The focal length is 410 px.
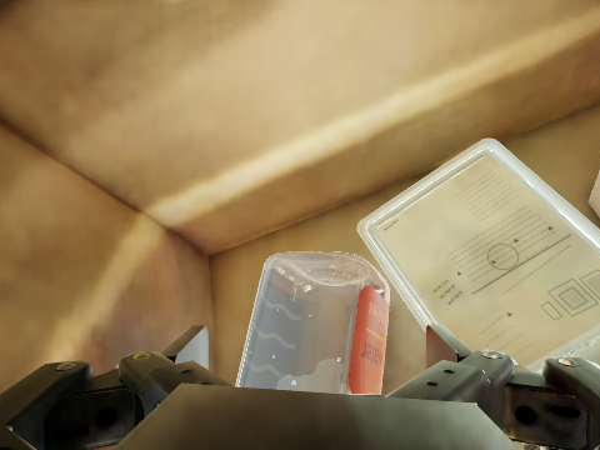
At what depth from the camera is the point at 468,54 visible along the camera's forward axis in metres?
0.197

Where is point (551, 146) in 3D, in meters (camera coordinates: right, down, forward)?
(0.152, -0.047, 0.239)

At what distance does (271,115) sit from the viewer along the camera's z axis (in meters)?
0.209

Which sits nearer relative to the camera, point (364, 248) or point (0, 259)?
point (0, 259)

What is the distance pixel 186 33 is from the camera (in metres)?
0.168

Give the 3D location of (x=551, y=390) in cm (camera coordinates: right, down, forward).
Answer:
(6.6, 4.3, 10.4)

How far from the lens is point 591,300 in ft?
0.582

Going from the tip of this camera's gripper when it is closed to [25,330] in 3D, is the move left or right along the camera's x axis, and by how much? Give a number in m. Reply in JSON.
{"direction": "left", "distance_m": 0.110}

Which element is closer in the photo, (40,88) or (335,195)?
(40,88)

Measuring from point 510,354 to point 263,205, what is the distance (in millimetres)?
164

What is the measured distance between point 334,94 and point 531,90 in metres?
0.115

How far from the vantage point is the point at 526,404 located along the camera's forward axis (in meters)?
0.105

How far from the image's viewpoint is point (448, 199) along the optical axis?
22.8 centimetres

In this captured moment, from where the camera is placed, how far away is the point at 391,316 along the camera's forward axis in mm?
232

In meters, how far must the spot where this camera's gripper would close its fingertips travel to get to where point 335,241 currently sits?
0.104

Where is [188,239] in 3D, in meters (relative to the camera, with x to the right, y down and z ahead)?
(-0.077, 0.010, 0.285)

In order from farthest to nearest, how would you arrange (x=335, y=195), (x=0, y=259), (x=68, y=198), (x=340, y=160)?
1. (x=335, y=195)
2. (x=340, y=160)
3. (x=68, y=198)
4. (x=0, y=259)

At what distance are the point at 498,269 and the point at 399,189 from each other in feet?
0.292

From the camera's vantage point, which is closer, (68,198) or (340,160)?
(68,198)

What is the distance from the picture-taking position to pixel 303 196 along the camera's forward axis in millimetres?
267

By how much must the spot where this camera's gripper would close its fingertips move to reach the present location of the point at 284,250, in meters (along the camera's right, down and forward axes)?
(-0.018, -0.031, 0.109)

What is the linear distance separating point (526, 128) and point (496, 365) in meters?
0.194

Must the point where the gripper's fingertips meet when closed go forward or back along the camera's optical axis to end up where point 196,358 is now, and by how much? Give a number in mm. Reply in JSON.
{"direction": "back", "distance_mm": 27}

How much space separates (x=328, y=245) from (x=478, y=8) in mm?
157

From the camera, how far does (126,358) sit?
117 millimetres

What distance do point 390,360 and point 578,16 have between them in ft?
0.644

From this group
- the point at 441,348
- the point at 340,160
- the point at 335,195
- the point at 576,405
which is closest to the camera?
the point at 576,405
